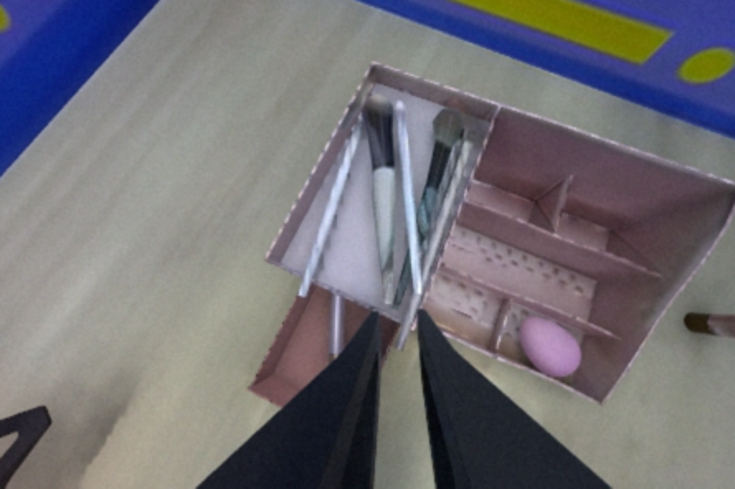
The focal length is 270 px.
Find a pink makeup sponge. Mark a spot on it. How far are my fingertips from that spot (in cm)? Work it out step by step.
Where the fingertips would meet: pixel (398, 322), depth ≈ 10.8 cm
Pink makeup sponge: pixel (560, 352), depth ≈ 21.1 cm
Ahead = object depth − fingertip depth = 21.1 − 10.8 = 10.3 cm
Right of the fingertips ≈ 13.0 cm
Down from the fingertips ≈ 6.2 cm
Straight-line distance = √(ahead² + right² + down²) = √(10.3² + 13.0² + 6.2²) = 17.7 cm
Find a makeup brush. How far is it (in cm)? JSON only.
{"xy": [380, 108], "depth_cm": 18.7}
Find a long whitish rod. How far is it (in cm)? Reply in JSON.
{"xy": [408, 202], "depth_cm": 17.3}
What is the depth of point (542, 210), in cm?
25.3
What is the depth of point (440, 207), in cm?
18.3
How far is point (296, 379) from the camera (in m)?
0.24
